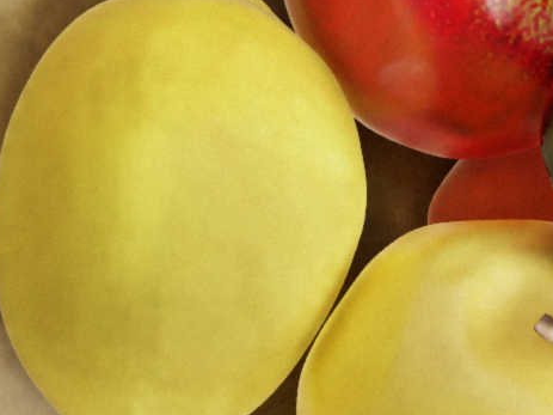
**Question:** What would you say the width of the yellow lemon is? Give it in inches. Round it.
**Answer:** 3

